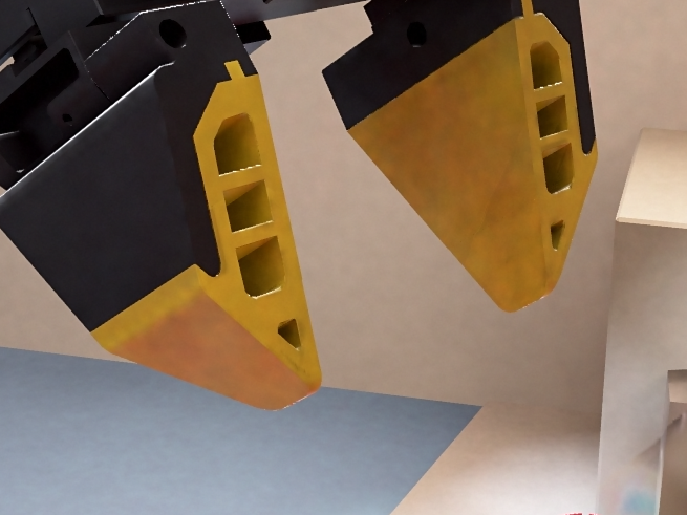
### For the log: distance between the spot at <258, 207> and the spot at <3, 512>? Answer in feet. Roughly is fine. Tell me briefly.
Best guess: 6 feet.

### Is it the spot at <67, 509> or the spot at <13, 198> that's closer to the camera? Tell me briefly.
the spot at <13, 198>

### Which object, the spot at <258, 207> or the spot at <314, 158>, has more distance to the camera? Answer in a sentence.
The spot at <314, 158> is more distant.

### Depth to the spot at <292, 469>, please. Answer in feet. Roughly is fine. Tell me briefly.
8 feet or so.

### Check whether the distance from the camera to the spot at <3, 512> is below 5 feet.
no

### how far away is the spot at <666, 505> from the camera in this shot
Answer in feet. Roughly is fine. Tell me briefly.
About 7 feet.

